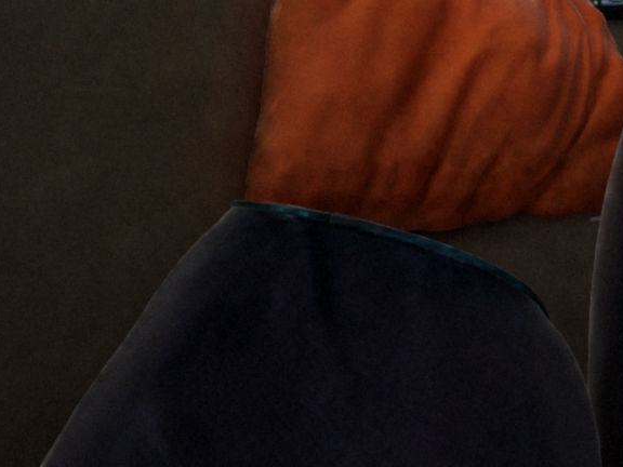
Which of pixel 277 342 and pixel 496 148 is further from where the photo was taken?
pixel 496 148

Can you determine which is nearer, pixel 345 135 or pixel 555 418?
pixel 555 418

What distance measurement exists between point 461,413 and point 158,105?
0.715 feet

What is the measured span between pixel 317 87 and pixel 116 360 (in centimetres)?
19.8

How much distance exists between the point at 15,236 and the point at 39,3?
11.0 centimetres

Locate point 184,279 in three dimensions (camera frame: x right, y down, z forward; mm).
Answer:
(-53, 19, 139)

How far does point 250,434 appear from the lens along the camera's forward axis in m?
0.089

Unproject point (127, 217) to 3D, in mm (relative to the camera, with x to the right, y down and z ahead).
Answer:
(-105, -9, 190)

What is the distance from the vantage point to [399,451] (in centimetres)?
8.4

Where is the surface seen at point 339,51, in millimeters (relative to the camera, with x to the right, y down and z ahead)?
(21, -131, 231)

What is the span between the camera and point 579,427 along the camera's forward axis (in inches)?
4.00

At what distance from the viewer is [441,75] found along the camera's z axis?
25.0 centimetres

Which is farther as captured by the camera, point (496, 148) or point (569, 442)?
point (496, 148)

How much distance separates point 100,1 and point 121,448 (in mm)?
210

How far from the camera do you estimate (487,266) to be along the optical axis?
12.3 cm

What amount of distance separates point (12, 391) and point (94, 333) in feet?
0.126

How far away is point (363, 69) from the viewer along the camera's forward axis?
0.231m

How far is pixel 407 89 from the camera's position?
9.50 inches

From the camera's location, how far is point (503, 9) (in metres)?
0.266

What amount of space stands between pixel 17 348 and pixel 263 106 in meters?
0.203

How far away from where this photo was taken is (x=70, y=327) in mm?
174

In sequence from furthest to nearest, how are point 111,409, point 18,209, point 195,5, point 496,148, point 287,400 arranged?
1. point 496,148
2. point 195,5
3. point 18,209
4. point 111,409
5. point 287,400

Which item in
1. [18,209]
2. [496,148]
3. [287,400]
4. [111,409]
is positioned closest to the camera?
[287,400]
